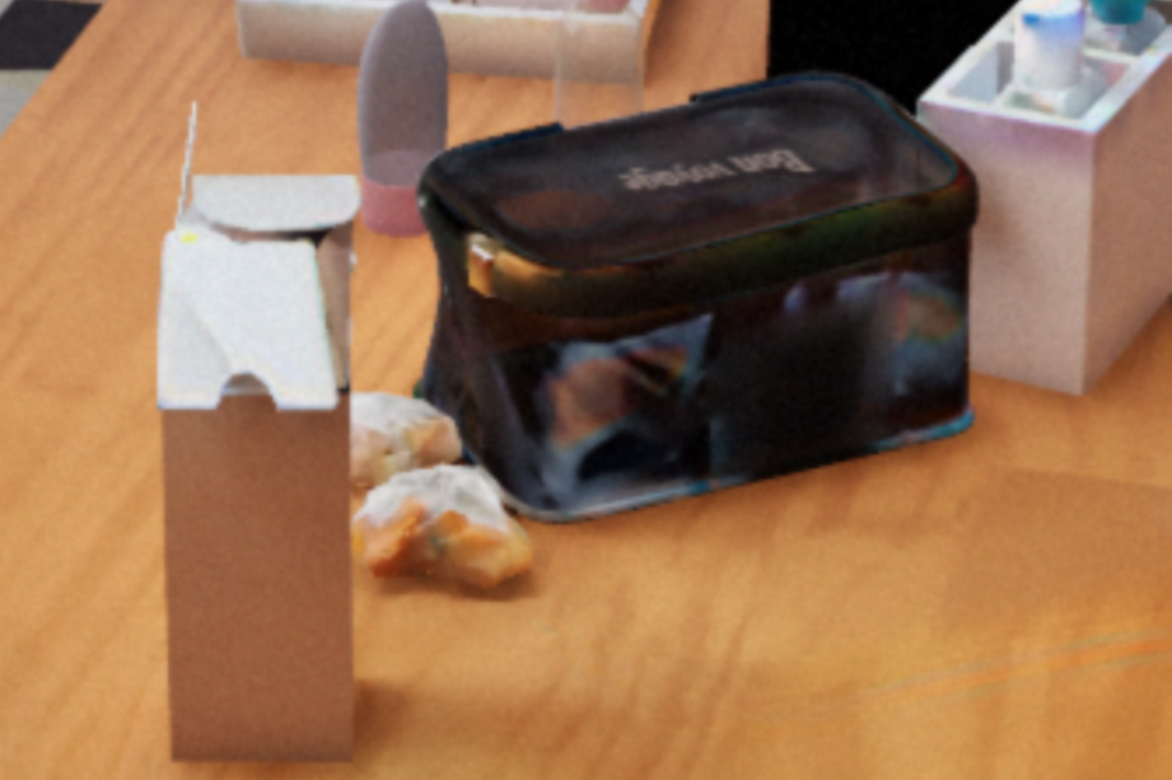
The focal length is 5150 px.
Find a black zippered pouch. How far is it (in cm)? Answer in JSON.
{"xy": [704, 323], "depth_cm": 166.6}
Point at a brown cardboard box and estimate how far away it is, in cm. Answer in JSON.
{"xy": [285, 648], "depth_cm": 154.0}
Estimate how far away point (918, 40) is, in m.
1.918
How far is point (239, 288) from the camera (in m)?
1.511
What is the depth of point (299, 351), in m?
1.474
